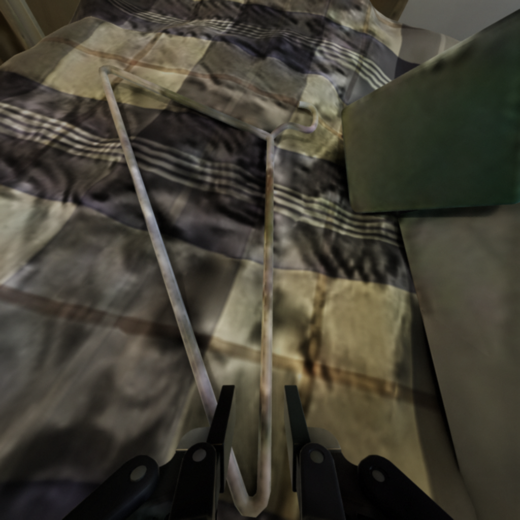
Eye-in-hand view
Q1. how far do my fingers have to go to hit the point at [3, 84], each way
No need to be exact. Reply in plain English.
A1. Head 12 inches to the left, 11 inches up and 5 inches forward.

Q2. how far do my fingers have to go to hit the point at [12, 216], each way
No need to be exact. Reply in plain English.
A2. Head 8 inches to the left, 5 inches up and 2 inches forward.

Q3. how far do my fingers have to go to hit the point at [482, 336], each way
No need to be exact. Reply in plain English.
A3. Head 6 inches to the right, 1 inch up and 1 inch forward.

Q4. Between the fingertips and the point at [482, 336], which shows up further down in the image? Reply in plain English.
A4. In the image, the fingertips appear further down.

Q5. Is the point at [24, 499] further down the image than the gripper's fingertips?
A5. Yes.

